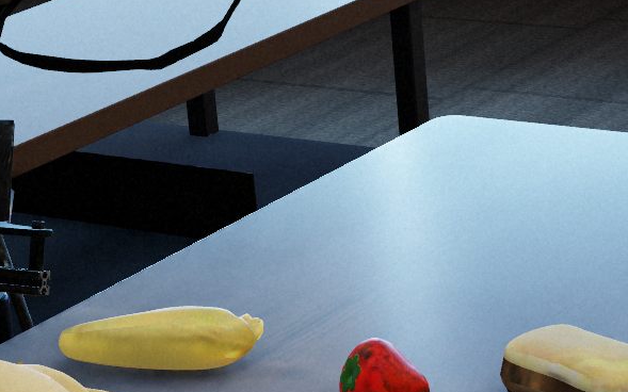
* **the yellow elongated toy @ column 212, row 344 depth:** 1.27m
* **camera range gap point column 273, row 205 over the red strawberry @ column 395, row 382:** 0.35m
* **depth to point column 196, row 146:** 1.78m
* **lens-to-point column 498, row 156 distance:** 1.59m
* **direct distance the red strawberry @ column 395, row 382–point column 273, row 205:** 0.37m
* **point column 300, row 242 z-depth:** 1.47m
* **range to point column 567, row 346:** 1.18m
